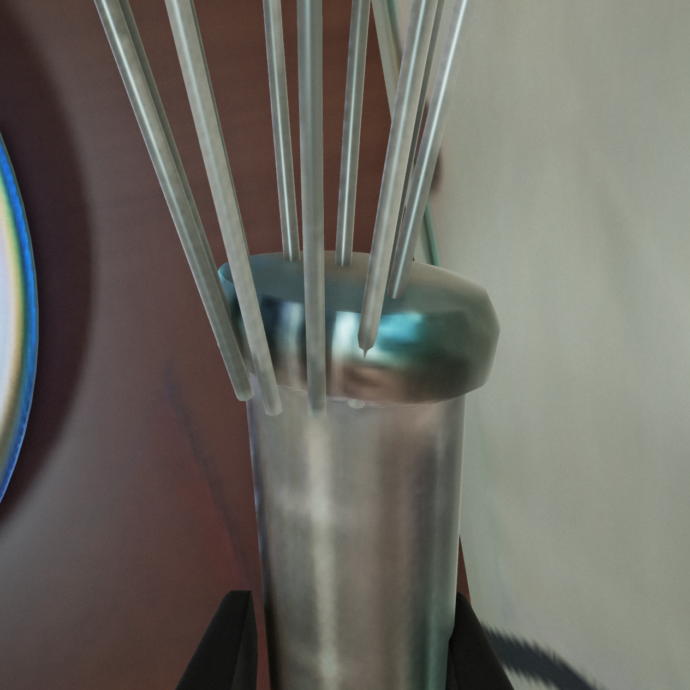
The camera is separated from the point at (554, 653) by 19 cm.
The range from the camera to the whisk at (341, 420) is 7 cm.
For the point at (582, 272) versus the point at (226, 343), the deeper object is the point at (582, 272).
Of the point at (666, 53) and the point at (405, 409), the one nearer the lens is the point at (405, 409).
